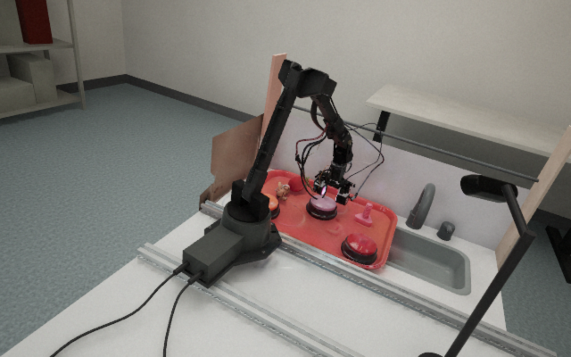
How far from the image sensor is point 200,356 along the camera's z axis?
1.758ft

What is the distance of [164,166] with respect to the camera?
2484mm

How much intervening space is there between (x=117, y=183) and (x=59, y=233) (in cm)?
53.0

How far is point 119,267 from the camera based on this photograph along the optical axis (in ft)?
5.295

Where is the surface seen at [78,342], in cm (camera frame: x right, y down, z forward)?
(-31.8, 25.2, 52.4)

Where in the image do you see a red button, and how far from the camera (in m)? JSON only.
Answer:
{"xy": [356, 252], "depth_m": 0.780}

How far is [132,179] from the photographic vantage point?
2.267 m

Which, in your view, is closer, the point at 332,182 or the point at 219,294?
the point at 219,294

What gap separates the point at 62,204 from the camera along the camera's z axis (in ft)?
6.346

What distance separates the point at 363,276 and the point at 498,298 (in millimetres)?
329

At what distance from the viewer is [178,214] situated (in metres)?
2.028

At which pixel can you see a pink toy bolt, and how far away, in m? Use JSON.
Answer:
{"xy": [363, 220], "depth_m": 0.921}

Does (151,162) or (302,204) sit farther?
(151,162)

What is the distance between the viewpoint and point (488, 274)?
840 millimetres

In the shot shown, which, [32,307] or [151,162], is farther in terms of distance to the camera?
[151,162]

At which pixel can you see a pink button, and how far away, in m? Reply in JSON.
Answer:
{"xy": [326, 206], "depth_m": 0.907}

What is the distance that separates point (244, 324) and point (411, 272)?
41.9 cm

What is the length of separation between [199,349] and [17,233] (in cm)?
165.8

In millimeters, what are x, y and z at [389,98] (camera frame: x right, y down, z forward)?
(692, -531, 2266)

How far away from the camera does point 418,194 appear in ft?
3.168
